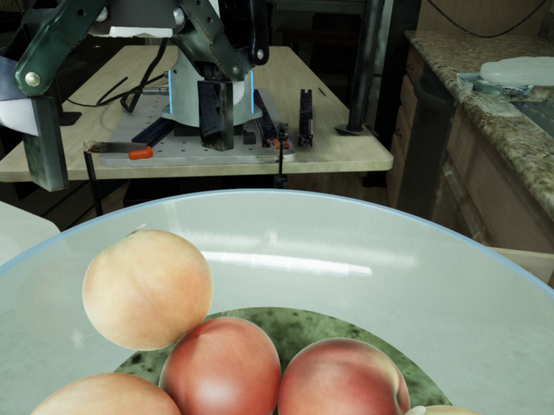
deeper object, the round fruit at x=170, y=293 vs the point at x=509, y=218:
The point at x=509, y=218.
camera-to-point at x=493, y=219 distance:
79.1 cm.
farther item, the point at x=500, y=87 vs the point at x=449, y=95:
The point at x=449, y=95.
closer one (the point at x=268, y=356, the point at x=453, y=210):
The point at x=268, y=356.
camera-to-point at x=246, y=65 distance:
23.6 cm.
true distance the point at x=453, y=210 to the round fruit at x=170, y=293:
98.3 cm.
